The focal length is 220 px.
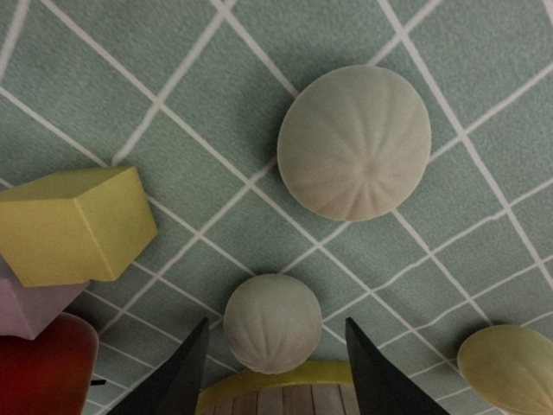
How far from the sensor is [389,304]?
0.441 ft

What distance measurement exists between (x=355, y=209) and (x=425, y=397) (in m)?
0.07

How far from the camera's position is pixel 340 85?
0.197 feet

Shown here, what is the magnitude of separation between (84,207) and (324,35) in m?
0.10

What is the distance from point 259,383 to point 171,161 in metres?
0.15

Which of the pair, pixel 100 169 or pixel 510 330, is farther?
pixel 510 330

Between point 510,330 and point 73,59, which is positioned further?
point 510,330

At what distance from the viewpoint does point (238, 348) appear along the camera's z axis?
3.97 inches

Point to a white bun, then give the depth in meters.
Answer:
(272, 305), 0.099 meters

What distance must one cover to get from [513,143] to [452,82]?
1.57 inches

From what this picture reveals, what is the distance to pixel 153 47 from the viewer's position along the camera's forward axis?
0.256 ft

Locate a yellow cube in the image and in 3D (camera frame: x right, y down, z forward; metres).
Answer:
[75, 220], at (-0.063, 0.004, 0.069)

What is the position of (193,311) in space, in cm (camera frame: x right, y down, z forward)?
(-5.1, 6.4, 13.6)

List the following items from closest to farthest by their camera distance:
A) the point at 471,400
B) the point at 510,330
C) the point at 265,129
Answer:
the point at 265,129, the point at 510,330, the point at 471,400

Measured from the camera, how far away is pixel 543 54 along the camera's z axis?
0.08 metres

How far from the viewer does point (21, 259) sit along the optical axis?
0.246 feet

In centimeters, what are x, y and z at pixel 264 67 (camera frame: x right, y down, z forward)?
(-0.4, -5.1, 8.1)

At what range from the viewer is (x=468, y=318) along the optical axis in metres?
0.14

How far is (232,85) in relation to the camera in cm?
8.4
